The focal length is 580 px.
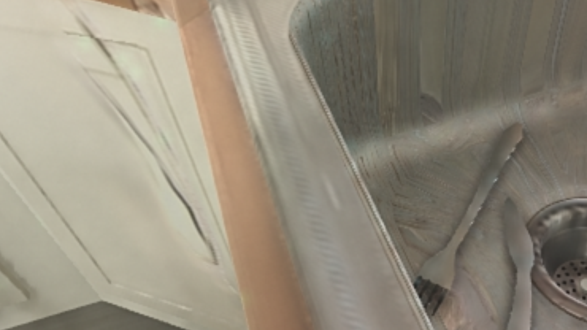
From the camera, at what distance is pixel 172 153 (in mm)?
685

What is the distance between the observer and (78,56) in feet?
1.985

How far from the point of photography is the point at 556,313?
1.443ft

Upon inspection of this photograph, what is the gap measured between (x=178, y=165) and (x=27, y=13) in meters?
0.238

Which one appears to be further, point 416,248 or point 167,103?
point 167,103

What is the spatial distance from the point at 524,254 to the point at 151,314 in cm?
96.8

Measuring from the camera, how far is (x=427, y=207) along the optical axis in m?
0.508

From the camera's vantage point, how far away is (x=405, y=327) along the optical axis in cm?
24.5

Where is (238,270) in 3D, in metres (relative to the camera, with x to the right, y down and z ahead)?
(-0.026, 0.050, 0.276)

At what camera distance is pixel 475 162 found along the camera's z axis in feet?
1.744

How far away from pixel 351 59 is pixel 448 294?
200 mm

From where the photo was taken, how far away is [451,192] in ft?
1.689

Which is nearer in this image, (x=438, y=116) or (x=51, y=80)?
(x=438, y=116)

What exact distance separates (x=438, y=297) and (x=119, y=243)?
2.151 ft

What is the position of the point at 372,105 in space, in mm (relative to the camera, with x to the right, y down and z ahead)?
(69, -53, 525)

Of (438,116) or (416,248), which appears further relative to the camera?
(438,116)

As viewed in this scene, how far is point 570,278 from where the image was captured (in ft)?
1.661

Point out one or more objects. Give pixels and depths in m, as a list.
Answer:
- silver utensil [441, 276]: 0.454 m
